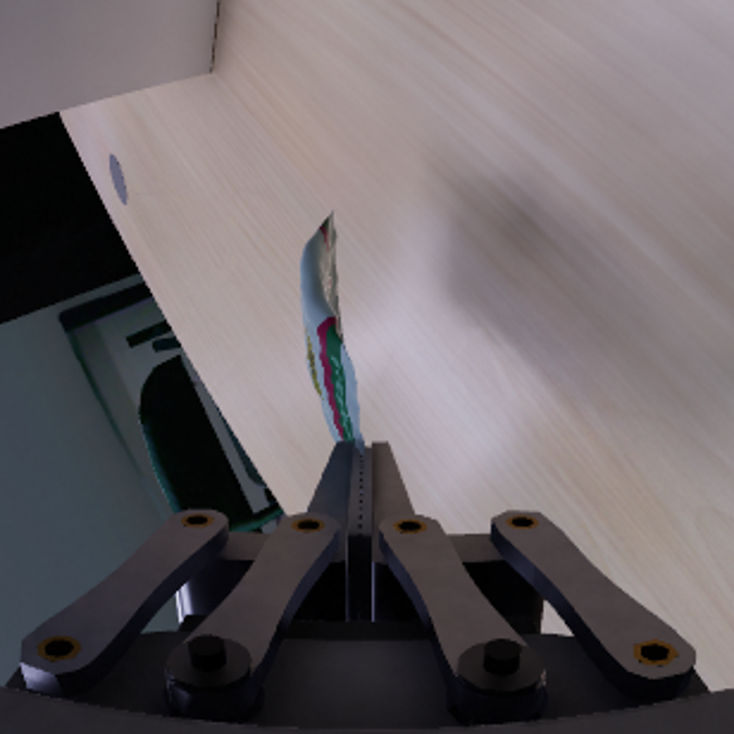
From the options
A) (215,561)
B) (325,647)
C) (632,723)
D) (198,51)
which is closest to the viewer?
(632,723)

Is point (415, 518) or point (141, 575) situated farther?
point (415, 518)

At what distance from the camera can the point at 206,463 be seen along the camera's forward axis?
1.510 m

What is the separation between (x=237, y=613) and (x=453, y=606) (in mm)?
30

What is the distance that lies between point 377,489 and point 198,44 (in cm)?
24.8

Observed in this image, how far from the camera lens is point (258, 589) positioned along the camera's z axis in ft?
0.310

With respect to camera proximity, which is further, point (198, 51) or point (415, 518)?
point (198, 51)

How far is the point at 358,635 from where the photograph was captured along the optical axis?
91 millimetres

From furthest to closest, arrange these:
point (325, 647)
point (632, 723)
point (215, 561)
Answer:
point (215, 561), point (325, 647), point (632, 723)

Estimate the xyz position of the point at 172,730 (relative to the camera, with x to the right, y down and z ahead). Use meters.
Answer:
(-0.019, 0.037, 0.059)

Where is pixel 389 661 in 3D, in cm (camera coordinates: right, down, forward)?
(0.3, 4.0, 8.5)

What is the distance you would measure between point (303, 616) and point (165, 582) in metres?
0.029

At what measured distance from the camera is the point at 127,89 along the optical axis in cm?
28.8

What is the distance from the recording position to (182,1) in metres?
0.263

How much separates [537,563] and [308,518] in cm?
4.2

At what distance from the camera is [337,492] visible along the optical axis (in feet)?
0.472

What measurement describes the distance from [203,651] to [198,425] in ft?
4.956

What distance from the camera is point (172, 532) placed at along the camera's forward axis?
11.2 centimetres

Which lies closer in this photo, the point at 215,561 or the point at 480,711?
the point at 480,711

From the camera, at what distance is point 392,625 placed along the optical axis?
9.4 centimetres

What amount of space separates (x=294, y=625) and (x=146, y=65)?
27.8cm

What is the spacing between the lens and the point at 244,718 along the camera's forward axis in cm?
7.8

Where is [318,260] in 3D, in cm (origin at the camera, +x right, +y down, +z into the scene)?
(-1.3, -2.8, 17.5)
